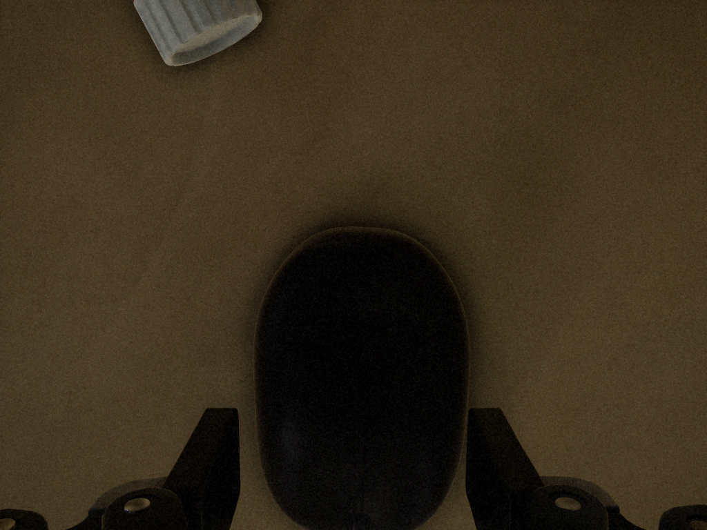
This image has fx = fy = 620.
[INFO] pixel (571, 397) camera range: 200 mm
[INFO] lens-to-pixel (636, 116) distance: 185 mm
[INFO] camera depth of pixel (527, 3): 178 mm
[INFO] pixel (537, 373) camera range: 199 mm
